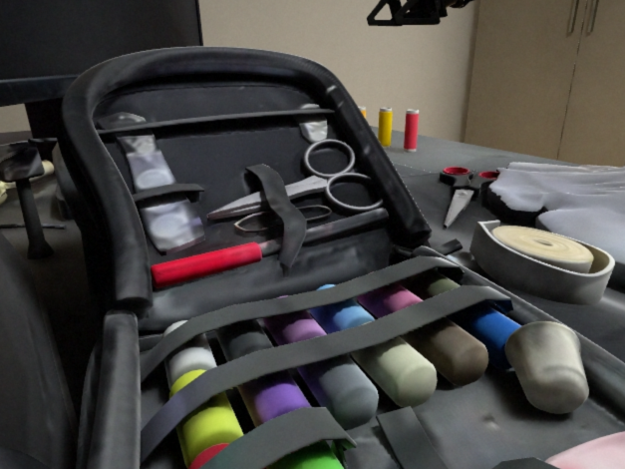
How far apart are the cream roll at column 577, row 263 and the silver thimble at column 552, row 359 in real space, point to point?
Answer:
roughly 11.3 cm
How much distance separates the camera from point column 3, row 245?
Answer:
roughly 22.3 cm
depth from camera for point column 540, row 238
Answer:
roughly 22.3 cm
